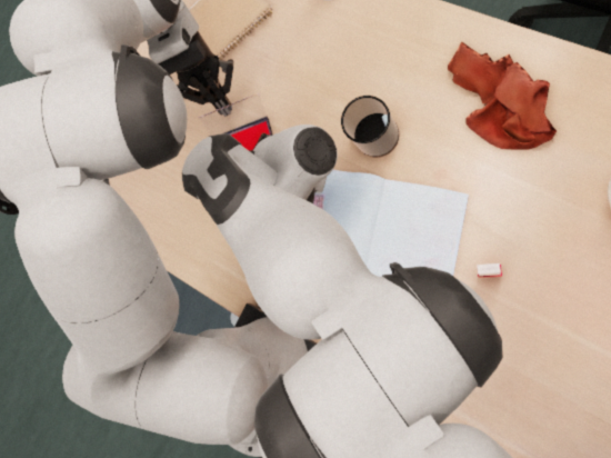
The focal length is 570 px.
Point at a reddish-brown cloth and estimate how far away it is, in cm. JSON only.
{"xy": [513, 118], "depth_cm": 95.4}
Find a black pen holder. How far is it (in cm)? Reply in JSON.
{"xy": [361, 111], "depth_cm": 103.5}
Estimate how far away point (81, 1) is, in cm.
55.0
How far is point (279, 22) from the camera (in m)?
1.19
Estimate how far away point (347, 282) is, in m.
0.48
